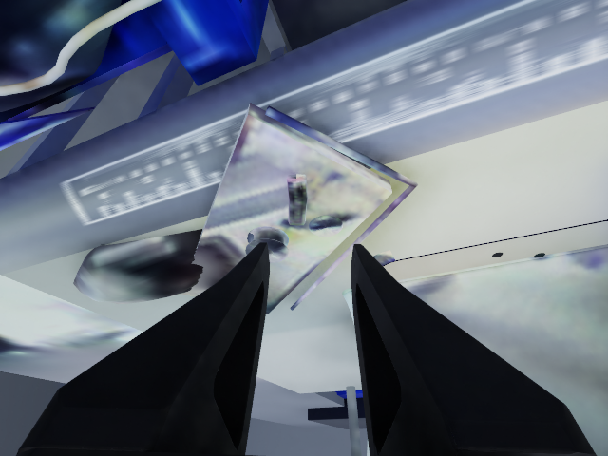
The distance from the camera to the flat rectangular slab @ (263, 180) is 12 cm.
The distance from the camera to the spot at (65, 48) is 9 cm.
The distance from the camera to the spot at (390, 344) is 7 cm.
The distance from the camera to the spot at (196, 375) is 5 cm.
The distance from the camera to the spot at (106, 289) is 17 cm.
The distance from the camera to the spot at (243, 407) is 9 cm.
